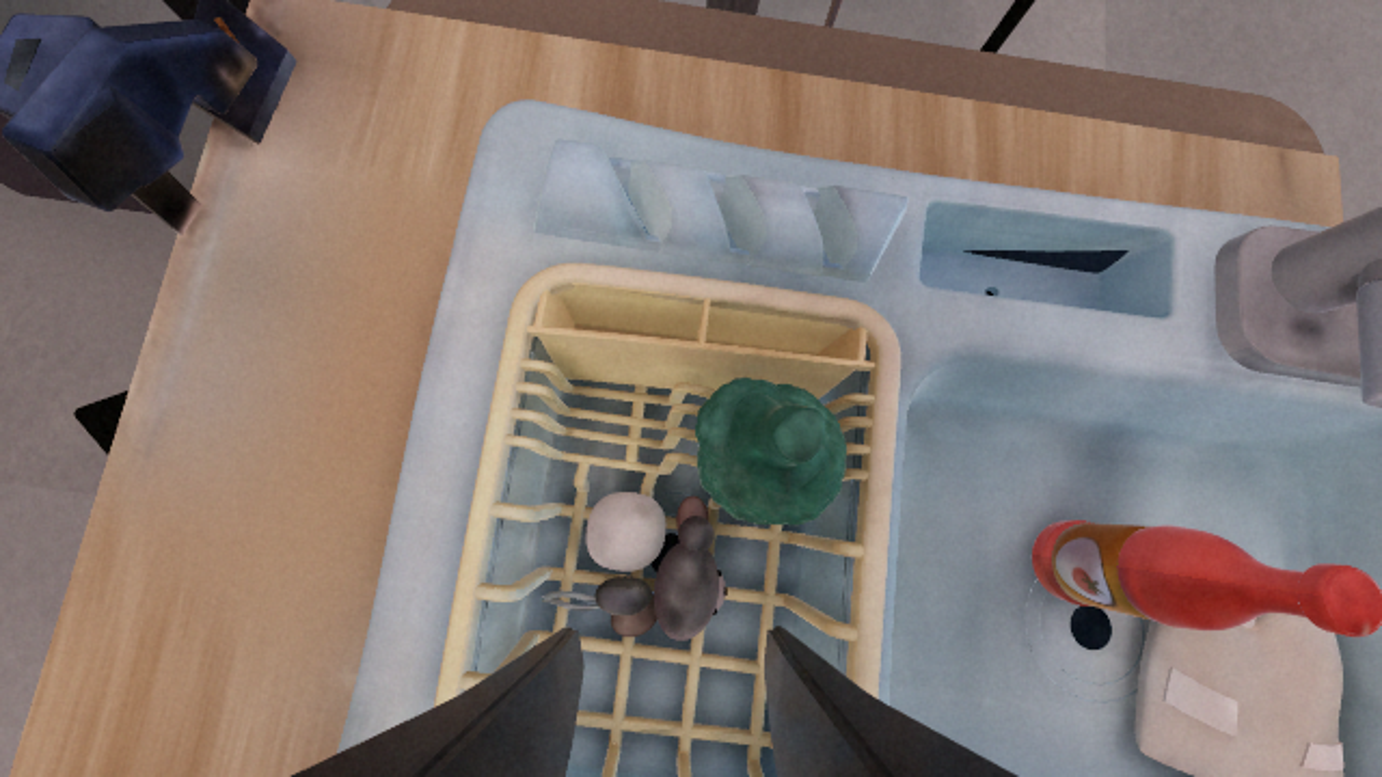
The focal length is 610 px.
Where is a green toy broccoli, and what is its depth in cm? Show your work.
Position in the image: (791, 482)
Edge pixels: (698, 451), (845, 451)
Span in the image = 845 - 698 = 147 px
Real span: about 4.7 cm
Depth = focal length * real span / span in the image = 610 * 4.7 / 147 = 19.5 cm
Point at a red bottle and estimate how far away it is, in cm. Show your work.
Position in the image: (1216, 596)
Edge pixels: (1199, 629), (1215, 535)
Span in the image = sqrt((1215 - 1199)^2 + (629 - 535)^2) = 95 px
Real span: about 2.9 cm
Depth = focal length * real span / span in the image = 610 * 2.9 / 95 = 18.6 cm
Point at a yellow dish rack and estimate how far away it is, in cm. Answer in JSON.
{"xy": [694, 359], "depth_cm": 20.9}
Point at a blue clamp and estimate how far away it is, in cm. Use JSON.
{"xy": [109, 117], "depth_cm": 23.0}
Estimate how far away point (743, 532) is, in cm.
24.1
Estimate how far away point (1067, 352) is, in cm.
21.5
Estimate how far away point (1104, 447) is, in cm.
26.5
